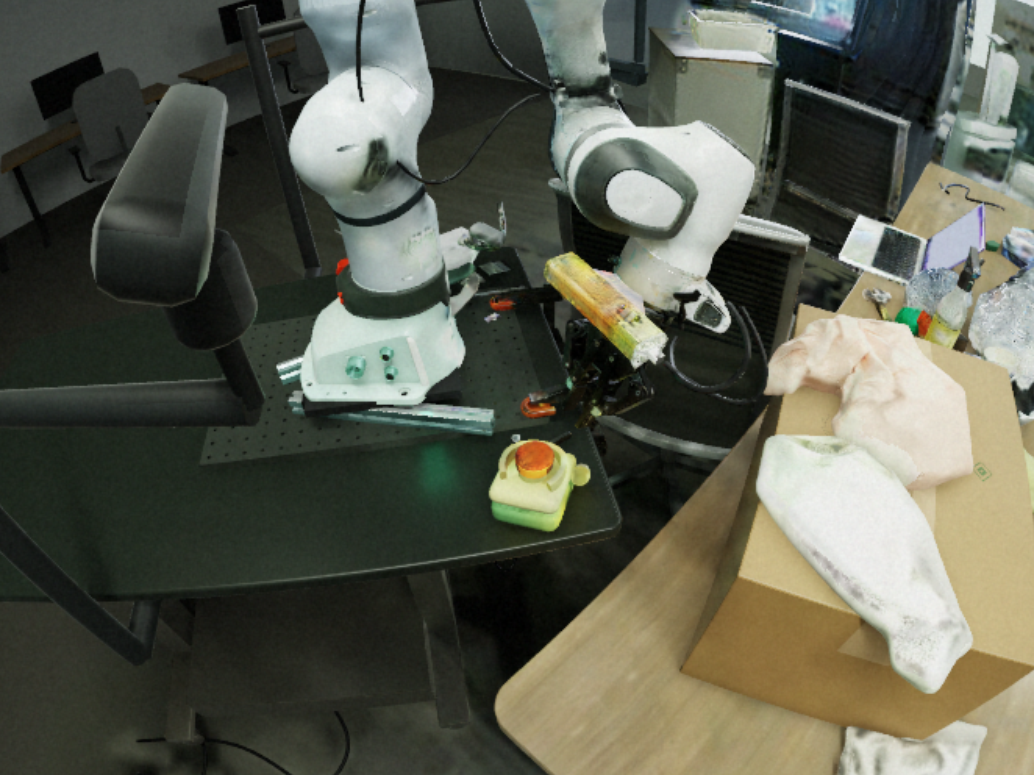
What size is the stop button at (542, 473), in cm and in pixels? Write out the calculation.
True size ≈ 9.3 cm
Endpoints: (525, 526), (553, 443)
Size in pixels = √((553 − 525)² + (526 − 443)²) = 88 px
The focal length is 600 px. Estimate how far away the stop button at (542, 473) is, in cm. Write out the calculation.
Depth = focal length × true size / size in pixels = 600 × 9.3 / 88 = 63.4 cm
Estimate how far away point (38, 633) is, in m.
1.480
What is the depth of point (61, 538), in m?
0.665
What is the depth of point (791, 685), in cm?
53.7
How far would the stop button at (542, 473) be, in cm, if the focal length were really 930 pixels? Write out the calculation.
Depth = focal length × true size / size in pixels = 930 × 9.3 / 88 = 98.3 cm
